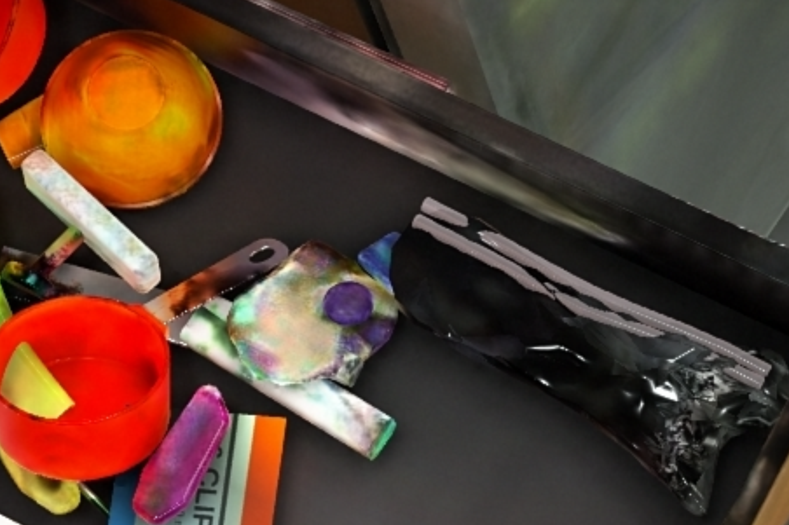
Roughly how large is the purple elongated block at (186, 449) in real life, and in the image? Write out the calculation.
True span ~ 5.9 cm
Edges: (147, 521), (218, 391)
Span in the image = sqrt((218 - 147)**2 + (521 - 391)**2) = 148 px
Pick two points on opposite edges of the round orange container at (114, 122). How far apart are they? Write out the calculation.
True span ~ 7.4 cm
Edges: (59, 63), (181, 193)
Span in the image = sqrt((181 - 59)**2 + (193 - 63)**2) = 178 px
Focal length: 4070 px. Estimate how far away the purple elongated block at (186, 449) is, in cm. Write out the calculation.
Distance = focal length * true span / span in the image = 4070 * 5.9 / 148 = 162.2 cm
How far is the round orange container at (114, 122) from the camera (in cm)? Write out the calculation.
Distance = focal length * true span / span in the image = 4070 * 7.4 / 178 = 169.2 cm
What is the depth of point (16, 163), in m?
1.69
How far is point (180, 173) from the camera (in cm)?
166.7
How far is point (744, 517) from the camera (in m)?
1.53
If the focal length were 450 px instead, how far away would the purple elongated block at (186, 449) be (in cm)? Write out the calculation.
Distance = focal length * true span / span in the image = 450 * 5.9 / 148 = 17.9 cm
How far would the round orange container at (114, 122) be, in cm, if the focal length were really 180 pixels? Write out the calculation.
Distance = focal length * true span / span in the image = 180 * 7.4 / 178 = 7.5 cm
